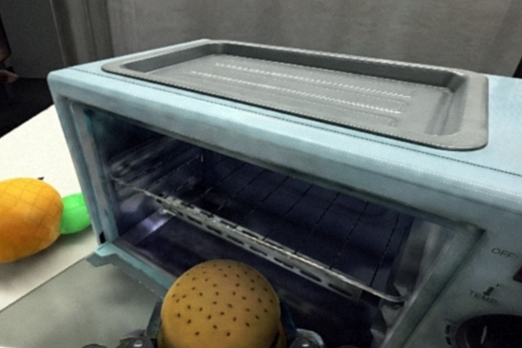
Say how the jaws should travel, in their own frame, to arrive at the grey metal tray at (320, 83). Right 7.3 centimeters, up 14.2 centimeters, forward 6.6 centimeters.
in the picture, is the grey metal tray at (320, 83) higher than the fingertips Yes.
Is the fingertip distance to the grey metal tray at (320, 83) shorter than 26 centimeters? Yes.
